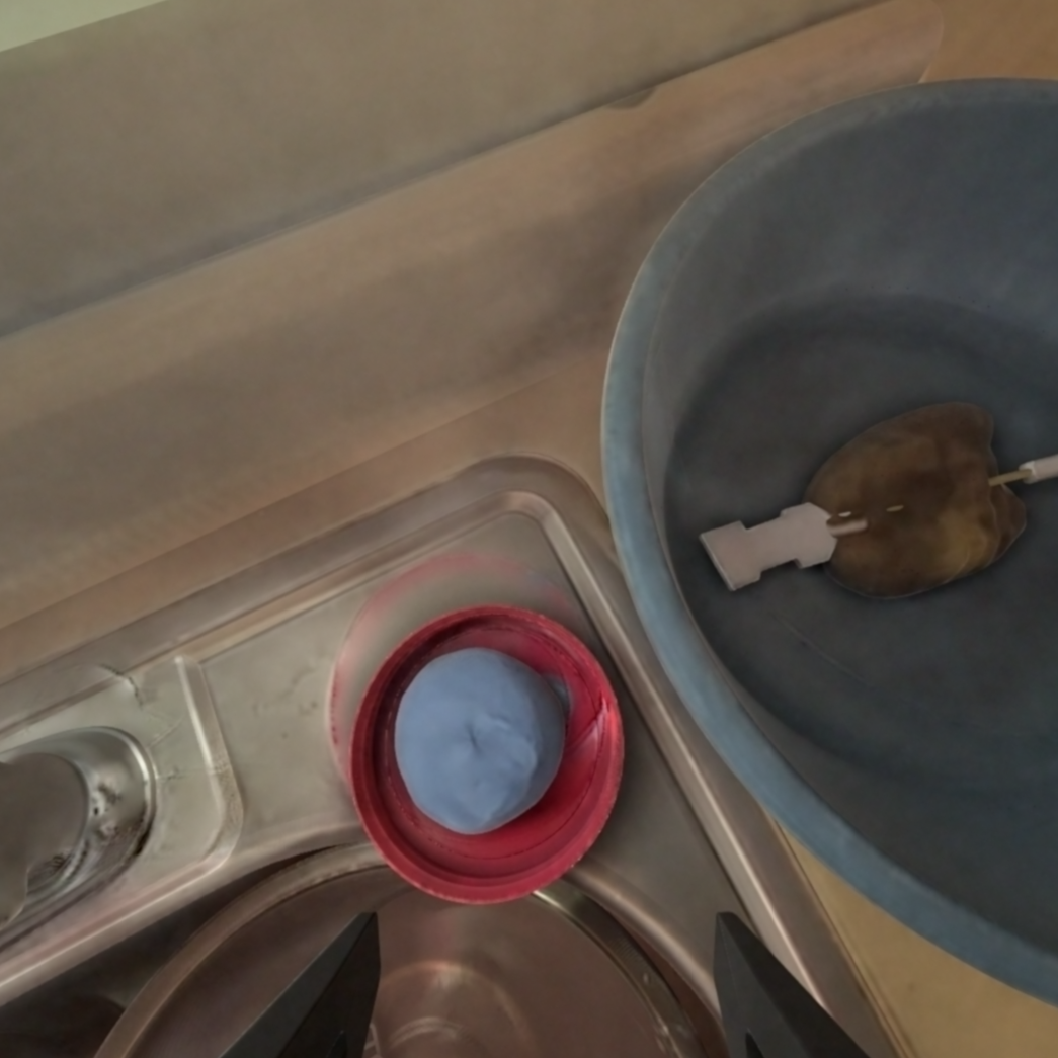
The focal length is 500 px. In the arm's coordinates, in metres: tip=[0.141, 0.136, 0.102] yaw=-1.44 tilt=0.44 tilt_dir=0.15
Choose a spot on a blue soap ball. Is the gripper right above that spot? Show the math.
Blue soap ball: pixel (459, 717)
Spot straight below the gripper: (551, 807)
Error right in the picture ~ -0.028 m
Error up in the picture ~ 0.032 m
Picture right, in the arm's axes = (cos(yaw), sin(yaw)) = (cos(-1.44), sin(-1.44)) = (0.130, -0.991)
Picture up, in the arm's axes = (-sin(yaw), cos(yaw)) = (0.991, 0.130)
Move = error right * picture right + error up * picture up = -0.028 * (0.130, -0.991) + 0.032 * (0.991, 0.130) = (0.028, 0.032) m
New position = tip + move = (0.141, 0.136) + (0.028, 0.032) = (0.169, 0.168) m
Length of the move = sqrt(0.028**2 + 0.032**2) = 0.043 m
Lined up (within 0.02 m)? 0.043 >= 0.02, so no
